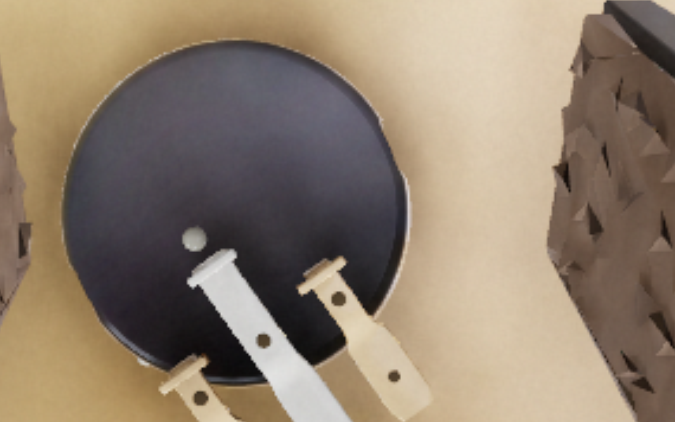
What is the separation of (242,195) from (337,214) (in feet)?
0.033

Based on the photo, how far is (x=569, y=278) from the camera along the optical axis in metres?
0.078

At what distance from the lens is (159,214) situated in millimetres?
88

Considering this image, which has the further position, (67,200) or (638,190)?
(67,200)

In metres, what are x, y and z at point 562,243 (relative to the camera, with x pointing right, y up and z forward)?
(0.021, -0.003, 0.082)

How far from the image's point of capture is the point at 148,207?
88 millimetres

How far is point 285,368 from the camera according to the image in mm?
85

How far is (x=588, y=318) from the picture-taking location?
75 mm

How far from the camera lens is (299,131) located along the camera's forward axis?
3.52 inches

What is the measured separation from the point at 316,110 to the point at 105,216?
0.081 feet

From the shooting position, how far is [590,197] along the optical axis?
0.074m

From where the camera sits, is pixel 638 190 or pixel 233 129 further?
pixel 233 129

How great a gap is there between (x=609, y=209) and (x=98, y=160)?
5.1 cm

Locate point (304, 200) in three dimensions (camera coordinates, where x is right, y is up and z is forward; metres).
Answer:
(-0.004, 0.001, 0.089)

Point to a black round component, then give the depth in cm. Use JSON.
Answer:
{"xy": [174, 190], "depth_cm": 8.8}

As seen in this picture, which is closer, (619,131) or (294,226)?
(619,131)

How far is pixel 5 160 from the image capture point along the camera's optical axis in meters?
0.077
